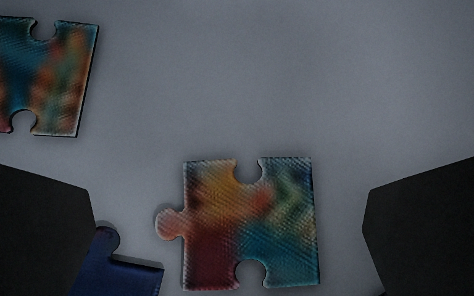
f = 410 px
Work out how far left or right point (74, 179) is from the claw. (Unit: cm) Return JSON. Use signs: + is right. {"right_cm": -5.7}
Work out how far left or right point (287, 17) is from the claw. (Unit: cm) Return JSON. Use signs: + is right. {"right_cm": 2.3}
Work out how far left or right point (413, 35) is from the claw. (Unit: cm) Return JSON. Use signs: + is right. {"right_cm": 7.4}
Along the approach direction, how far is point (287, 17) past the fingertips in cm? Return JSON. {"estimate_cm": 10.2}
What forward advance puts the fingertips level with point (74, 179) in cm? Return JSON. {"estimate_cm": 5.3}
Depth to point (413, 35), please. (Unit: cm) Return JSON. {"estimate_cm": 16.9}
